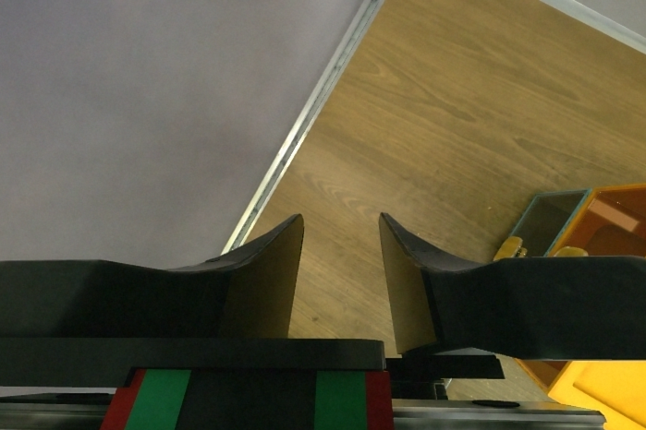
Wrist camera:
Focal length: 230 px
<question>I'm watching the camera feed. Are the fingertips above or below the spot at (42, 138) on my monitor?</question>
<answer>below</answer>
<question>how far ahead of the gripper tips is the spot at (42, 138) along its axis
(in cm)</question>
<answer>3.2</answer>
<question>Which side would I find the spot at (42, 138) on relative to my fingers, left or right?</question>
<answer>left</answer>
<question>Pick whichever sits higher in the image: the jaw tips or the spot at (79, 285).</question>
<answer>the jaw tips</answer>
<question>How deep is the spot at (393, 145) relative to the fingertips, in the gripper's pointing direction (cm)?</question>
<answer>16.2</answer>
